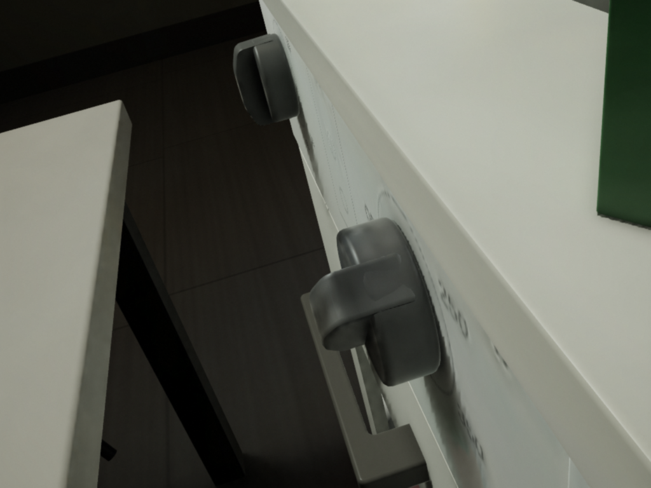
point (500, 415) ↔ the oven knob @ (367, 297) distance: 3.8 centimeters.
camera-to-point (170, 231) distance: 117.2 centimeters.
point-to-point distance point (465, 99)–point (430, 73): 1.2 centimeters.
